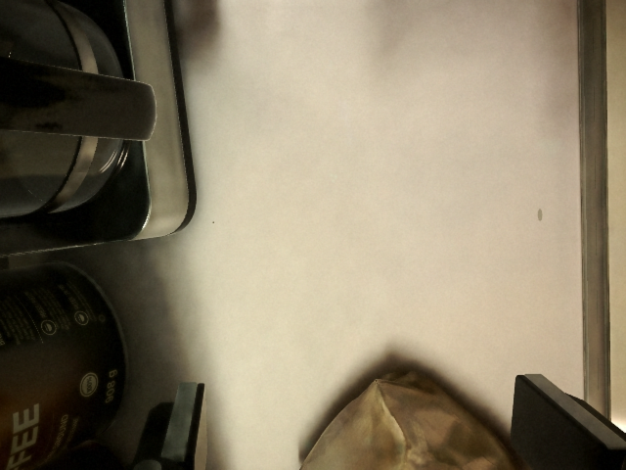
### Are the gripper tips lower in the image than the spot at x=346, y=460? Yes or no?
no

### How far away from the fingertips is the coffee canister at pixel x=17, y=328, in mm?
292 mm

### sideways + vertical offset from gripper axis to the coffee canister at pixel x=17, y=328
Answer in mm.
left: 191 mm, down: 62 mm

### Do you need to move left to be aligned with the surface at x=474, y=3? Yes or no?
no

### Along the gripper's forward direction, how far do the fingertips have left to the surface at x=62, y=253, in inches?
12.6 in

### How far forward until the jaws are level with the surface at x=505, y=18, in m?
0.143 m

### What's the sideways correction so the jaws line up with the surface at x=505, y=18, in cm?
right: 10.1 cm

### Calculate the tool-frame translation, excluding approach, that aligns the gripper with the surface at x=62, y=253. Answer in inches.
left: 7.6 in, down: 1.3 in

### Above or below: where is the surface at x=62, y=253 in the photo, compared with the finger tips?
above

